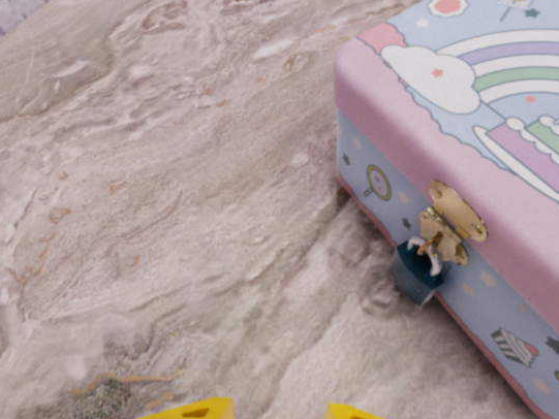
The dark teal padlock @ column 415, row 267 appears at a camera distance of 141 millimeters.
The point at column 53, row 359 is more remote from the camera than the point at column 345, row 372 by 27 millimeters.
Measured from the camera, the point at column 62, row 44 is 344 millimeters away.
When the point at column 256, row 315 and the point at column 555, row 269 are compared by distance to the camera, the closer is the point at column 555, row 269.
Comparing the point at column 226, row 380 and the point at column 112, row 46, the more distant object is the point at column 112, row 46.
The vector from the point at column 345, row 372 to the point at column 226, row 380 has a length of 59 millimeters.
